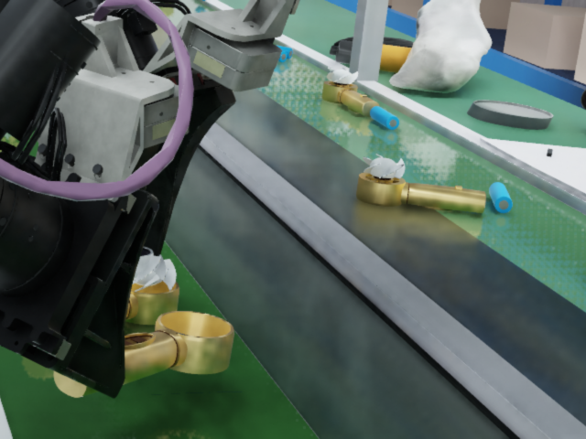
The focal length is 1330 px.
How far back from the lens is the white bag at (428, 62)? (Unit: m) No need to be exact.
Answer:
1.9
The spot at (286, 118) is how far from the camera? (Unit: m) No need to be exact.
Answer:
1.7
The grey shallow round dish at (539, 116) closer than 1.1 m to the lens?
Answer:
no
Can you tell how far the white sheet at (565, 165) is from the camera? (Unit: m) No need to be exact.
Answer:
1.5
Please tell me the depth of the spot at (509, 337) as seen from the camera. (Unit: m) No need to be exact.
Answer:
1.0
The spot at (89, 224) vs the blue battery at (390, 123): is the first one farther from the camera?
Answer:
no
